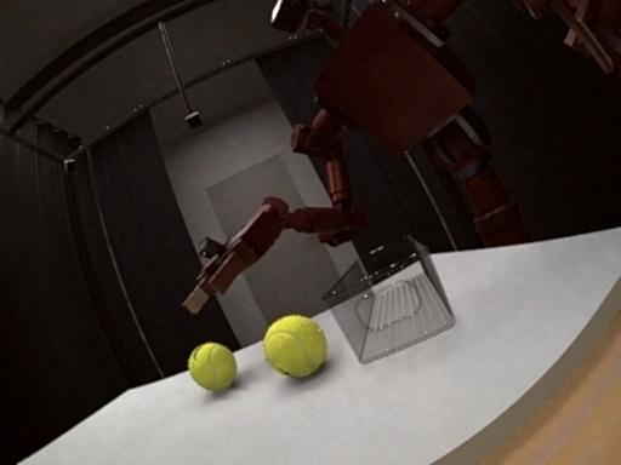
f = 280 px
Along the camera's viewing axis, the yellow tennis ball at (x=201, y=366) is 30.8 centimeters out.
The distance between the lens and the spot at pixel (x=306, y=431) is 16.1 centimeters.
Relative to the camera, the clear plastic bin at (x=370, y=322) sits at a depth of 33.1 centimeters.
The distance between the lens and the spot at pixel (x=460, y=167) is 63.0 centimeters.
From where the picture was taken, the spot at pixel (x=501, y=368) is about 12.2 centimeters away.
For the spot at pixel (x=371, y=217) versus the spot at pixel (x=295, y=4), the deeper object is the spot at pixel (x=371, y=217).
